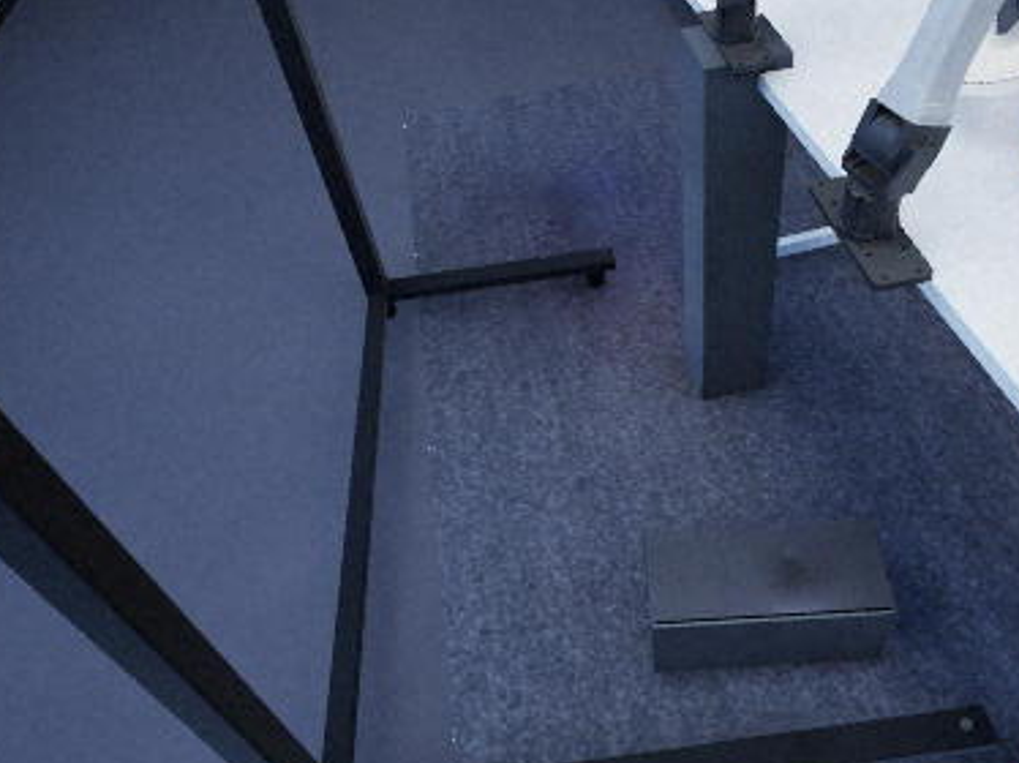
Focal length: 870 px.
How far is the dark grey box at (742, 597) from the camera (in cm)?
134.3
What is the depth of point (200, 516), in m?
1.79
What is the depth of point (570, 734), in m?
1.41
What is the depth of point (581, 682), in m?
1.46
